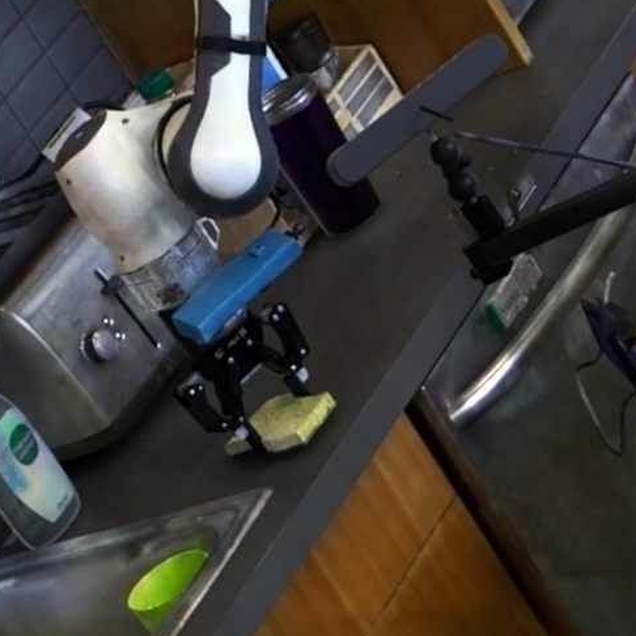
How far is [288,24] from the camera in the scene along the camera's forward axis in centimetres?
433.8

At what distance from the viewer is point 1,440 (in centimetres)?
384.1

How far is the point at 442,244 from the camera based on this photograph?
3989 mm

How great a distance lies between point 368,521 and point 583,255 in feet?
1.362

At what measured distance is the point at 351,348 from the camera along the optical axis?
388.3 centimetres

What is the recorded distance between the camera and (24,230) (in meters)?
4.044

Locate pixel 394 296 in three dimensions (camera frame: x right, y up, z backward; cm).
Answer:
(7.6, 2.1, -393.9)

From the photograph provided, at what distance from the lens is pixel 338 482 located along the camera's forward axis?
3.680m

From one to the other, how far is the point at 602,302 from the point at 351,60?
2.709 ft

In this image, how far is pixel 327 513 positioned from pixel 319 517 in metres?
0.013

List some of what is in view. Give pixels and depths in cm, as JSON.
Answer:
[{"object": "yellow sponge", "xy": [292, 420], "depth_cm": 374.3}]

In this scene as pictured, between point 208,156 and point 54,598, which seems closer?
point 208,156

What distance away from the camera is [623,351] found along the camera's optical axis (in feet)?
11.896

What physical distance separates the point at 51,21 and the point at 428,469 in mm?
898

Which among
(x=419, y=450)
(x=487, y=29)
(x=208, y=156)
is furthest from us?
(x=487, y=29)

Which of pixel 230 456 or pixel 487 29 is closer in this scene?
pixel 230 456

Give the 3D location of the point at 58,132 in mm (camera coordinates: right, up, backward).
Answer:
(-278, 198, -4247)

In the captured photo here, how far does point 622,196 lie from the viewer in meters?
3.139
